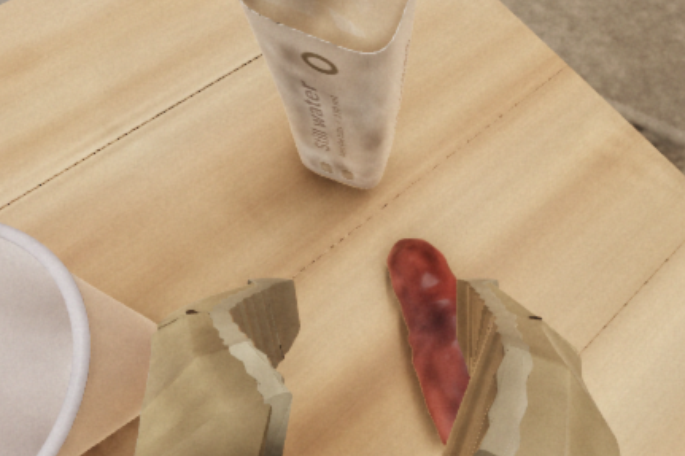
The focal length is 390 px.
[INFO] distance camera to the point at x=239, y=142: 10.8 inches.
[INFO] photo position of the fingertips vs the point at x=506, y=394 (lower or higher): Higher.
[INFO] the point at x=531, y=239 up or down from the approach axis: Down.
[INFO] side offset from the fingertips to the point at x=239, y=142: Left: 4.2 inches.
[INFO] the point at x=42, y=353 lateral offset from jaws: Left: 7.0 inches.
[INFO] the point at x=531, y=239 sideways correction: Right: 3.9 inches.
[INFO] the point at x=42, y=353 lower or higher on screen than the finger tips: Lower.
